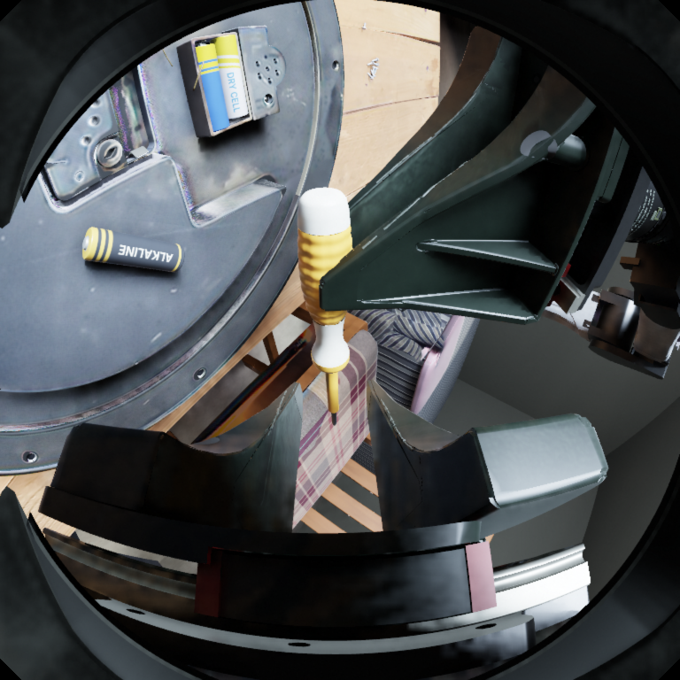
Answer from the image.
**pixel column 296, row 377 or pixel column 661, row 220 closer to fingers**
Pixel column 661, row 220 is the closer one.

**For the fingertips, which is closer: the grey perforated block at column 253, row 56 or pixel column 389, row 9?**
The grey perforated block at column 253, row 56, it's closer.

